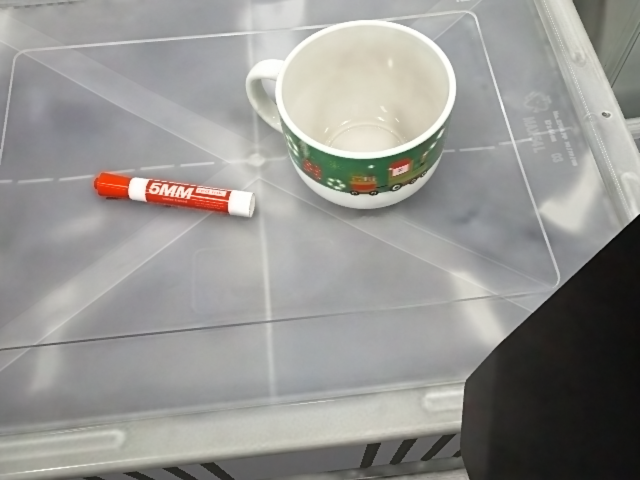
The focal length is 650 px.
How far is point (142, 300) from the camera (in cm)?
45.2
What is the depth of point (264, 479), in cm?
68.8
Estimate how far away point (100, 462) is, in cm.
39.0
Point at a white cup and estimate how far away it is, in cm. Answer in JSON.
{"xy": [345, 122], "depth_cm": 51.8}
